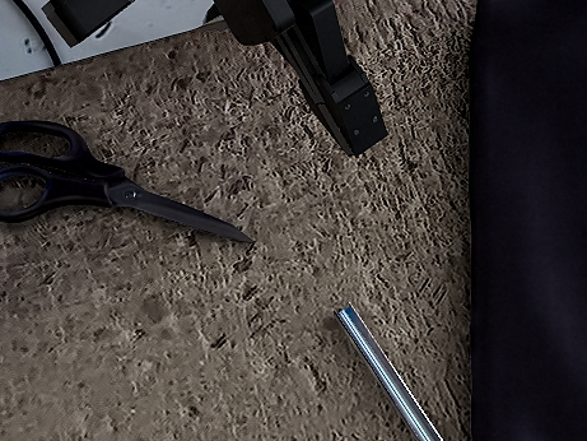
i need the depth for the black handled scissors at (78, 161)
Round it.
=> 32 inches.
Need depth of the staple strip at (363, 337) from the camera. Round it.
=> 30 inches.
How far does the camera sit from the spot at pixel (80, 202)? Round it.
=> 32 inches.
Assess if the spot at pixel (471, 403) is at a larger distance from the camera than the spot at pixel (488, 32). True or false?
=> False.
